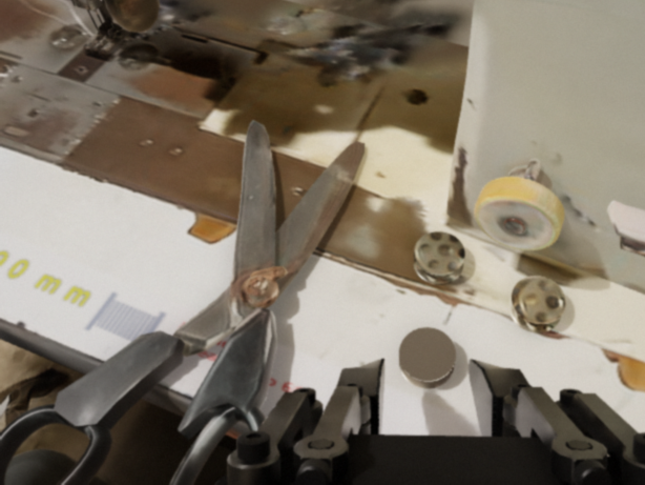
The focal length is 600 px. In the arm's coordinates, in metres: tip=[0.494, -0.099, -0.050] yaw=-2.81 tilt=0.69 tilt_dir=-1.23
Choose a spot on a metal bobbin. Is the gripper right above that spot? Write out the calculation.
Metal bobbin: at (436, 359)
Going straight down, the gripper lands at: (424, 392)
Offset right in the picture ≈ 0.005 m
Offset up in the picture ≈ 0.011 m
Picture right, in the arm's axes = (cos(yaw), sin(yaw)) = (cos(-2.81), sin(-2.81)) = (-0.946, -0.326)
Picture up, in the arm's axes = (-sin(yaw), cos(yaw)) = (0.326, -0.946)
Move = offset right * picture right + offset up * picture up = 0.005 * (-0.946, -0.326) + 0.011 * (0.326, -0.946) = (-0.001, -0.012) m
New position = tip + move = (0.494, -0.099) + (-0.001, -0.012) = (0.493, -0.111) m
Length of the move = sqrt((-0.001)^2 + (-0.012)^2) = 0.012 m
Lined up (within 0.02 m)? 0.012 < 0.02, so yes
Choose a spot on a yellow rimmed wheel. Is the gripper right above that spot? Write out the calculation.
Yellow rimmed wheel: at (538, 221)
Going straight down, the gripper lands at: (424, 392)
Offset right in the picture ≈ 0.045 m
Offset up in the picture ≈ 0.051 m
Picture right, in the arm's axes = (cos(yaw), sin(yaw)) = (cos(-2.81), sin(-2.81)) = (-0.946, -0.326)
Picture up, in the arm's axes = (-sin(yaw), cos(yaw)) = (0.326, -0.946)
Move = offset right * picture right + offset up * picture up = 0.045 * (-0.946, -0.326) + 0.051 * (0.326, -0.946) = (-0.026, -0.063) m
New position = tip + move = (0.494, -0.099) + (-0.026, -0.063) = (0.468, -0.162) m
Length of the move = sqrt((-0.026)^2 + (-0.063)^2) = 0.068 m
Lined up (within 0.02 m)? 0.068 >= 0.02, so no
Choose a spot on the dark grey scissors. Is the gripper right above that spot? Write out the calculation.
Dark grey scissors: at (108, 389)
Going straight down, the gripper lands at: (424, 392)
Offset right in the picture ≈ -0.130 m
Offset up in the picture ≈ -0.003 m
Picture right, in the arm's axes = (cos(yaw), sin(yaw)) = (cos(-2.81), sin(-2.81)) = (-0.946, -0.326)
Picture up, in the arm's axes = (-sin(yaw), cos(yaw)) = (0.326, -0.946)
Move = offset right * picture right + offset up * picture up = -0.130 * (-0.946, -0.326) + (-0.003) * (0.326, -0.946) = (0.122, 0.045) m
New position = tip + move = (0.494, -0.099) + (0.122, 0.045) = (0.616, -0.054) m
Length of the move = sqrt(0.122^2 + 0.045^2) = 0.130 m
Lined up (within 0.02 m)? 0.130 >= 0.02, so no
